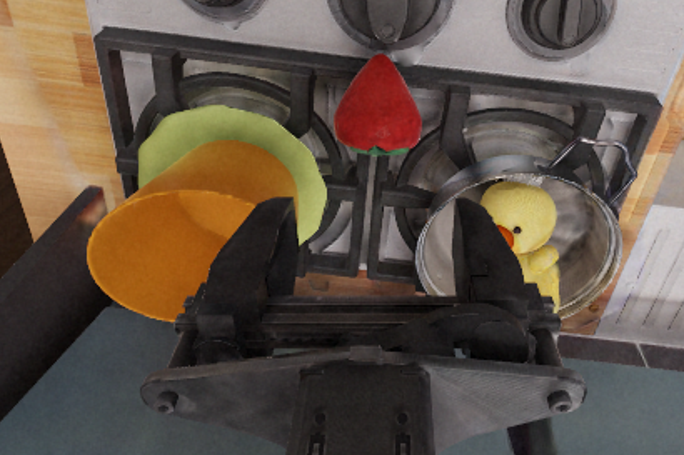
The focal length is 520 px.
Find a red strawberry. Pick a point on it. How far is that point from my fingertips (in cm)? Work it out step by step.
Where the fingertips would meet: pixel (373, 228), depth ≈ 17.4 cm
Red strawberry: pixel (391, 107), depth ≈ 22.3 cm
Forward = object depth − fingertip depth = 22.3 − 17.4 = 4.9 cm
Right of the fingertips ≈ 0.6 cm
Down from the fingertips ≈ -4.6 cm
Distance = √(forward² + right² + down²) = √(4.9² + 0.6² + (-4.6)²) = 6.7 cm
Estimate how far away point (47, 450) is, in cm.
22.6
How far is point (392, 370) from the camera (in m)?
0.112
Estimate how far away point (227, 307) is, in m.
0.128
